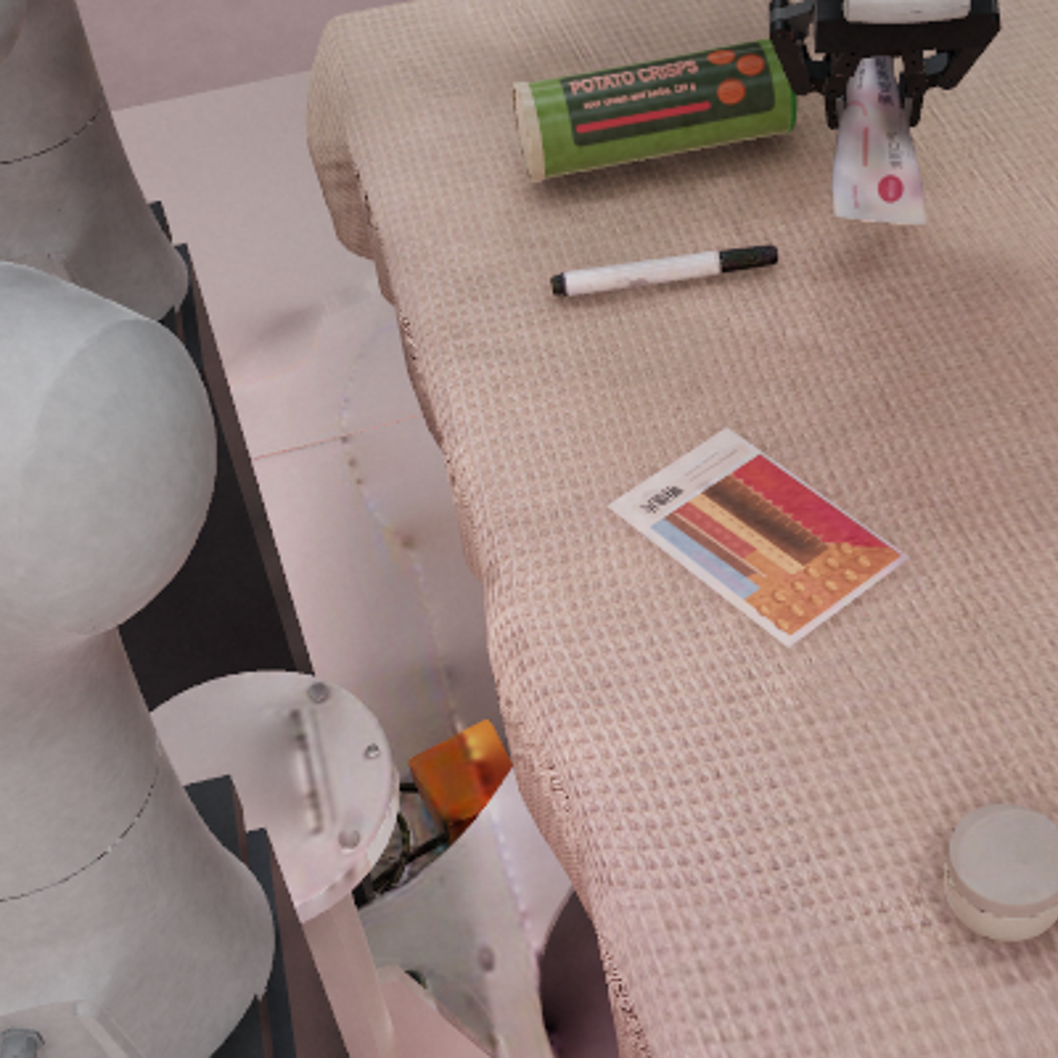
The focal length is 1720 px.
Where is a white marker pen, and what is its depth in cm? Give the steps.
Position in the image: (609, 276)
Opposite edges: (553, 286), (719, 262)
Apparent span = √((719 − 553)² + (286 − 262)²) = 168 px
Physical span ≈ 10.7 cm
Distance from the camera = focal length × physical span / apparent span = 1720 × 10.7 / 168 = 109.5 cm
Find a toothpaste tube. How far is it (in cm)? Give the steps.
Position in the image: (882, 178)
Opposite edges: (835, 140), (912, 140)
Apparent span = 912 − 835 = 77 px
Physical span ≈ 4.6 cm
Distance from the camera = focal length × physical span / apparent span = 1720 × 4.6 / 77 = 102.8 cm
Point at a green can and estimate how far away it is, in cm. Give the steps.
Position in the image: (601, 133)
Opposite edges: (656, 60), (673, 153)
Apparent span = √((673 − 656)² + (153 − 60)²) = 95 px
Physical span ≈ 6.2 cm
Distance from the camera = focal length × physical span / apparent span = 1720 × 6.2 / 95 = 112.3 cm
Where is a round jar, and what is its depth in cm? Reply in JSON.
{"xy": [979, 921], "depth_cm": 75.2}
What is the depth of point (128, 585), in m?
0.49
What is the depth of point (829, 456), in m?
0.98
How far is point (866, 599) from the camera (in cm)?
90.4
